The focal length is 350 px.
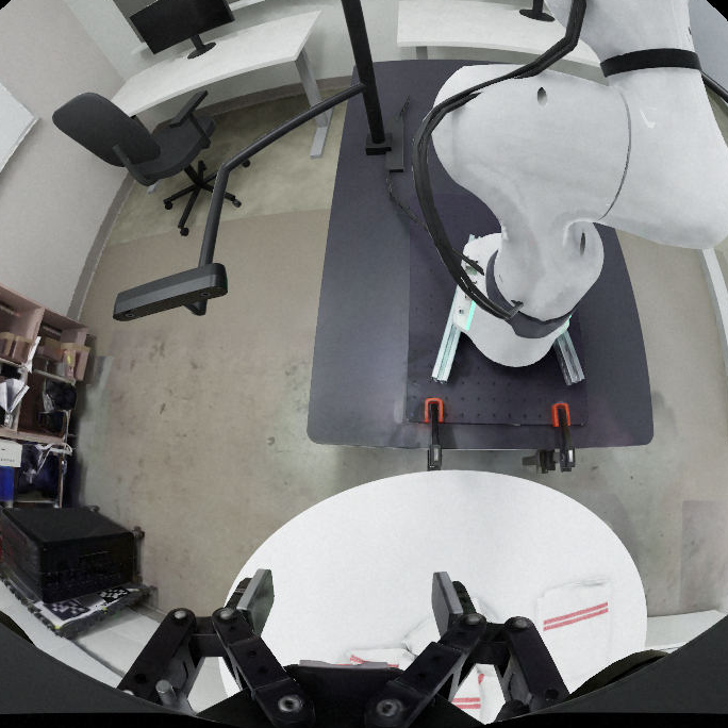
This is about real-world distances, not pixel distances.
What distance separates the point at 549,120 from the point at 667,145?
3.22 inches

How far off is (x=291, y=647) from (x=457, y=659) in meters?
0.655

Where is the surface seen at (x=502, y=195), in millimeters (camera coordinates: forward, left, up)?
(212, -96, 117)

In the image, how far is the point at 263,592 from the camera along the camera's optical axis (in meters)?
0.133

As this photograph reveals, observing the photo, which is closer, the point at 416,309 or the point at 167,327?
the point at 416,309

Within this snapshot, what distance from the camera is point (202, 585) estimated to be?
4.161 feet

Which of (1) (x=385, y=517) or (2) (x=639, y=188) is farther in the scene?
(1) (x=385, y=517)

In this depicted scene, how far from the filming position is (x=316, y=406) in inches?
22.90

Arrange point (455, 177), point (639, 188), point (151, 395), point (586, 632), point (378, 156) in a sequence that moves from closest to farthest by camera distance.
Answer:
1. point (639, 188)
2. point (455, 177)
3. point (586, 632)
4. point (378, 156)
5. point (151, 395)

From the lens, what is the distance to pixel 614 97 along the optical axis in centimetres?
13.8

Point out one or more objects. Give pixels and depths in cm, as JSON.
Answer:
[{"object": "white towel", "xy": [565, 632], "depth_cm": 44.4}]

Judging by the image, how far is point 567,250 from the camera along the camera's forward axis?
10.24 inches

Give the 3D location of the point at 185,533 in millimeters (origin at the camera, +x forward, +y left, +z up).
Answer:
(1350, 822, -778)

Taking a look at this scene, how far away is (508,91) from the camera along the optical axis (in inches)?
6.11

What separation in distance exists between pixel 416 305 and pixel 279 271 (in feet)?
3.980

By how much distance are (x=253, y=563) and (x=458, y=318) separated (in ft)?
1.887

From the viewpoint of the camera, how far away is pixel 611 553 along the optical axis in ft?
1.570

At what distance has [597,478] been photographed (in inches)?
45.24
